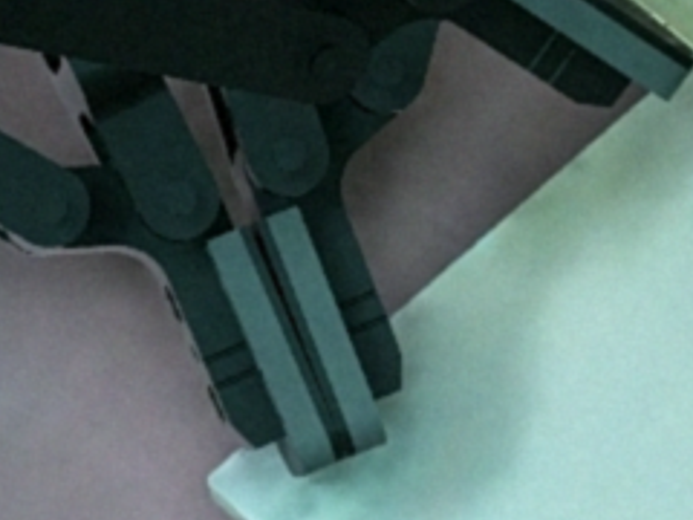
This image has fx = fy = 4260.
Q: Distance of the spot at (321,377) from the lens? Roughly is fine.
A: That's 63 cm.
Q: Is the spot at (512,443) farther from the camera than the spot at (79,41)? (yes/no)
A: yes
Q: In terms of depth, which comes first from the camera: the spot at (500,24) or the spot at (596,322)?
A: Closer: the spot at (500,24)
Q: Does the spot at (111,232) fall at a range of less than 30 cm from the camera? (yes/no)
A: no
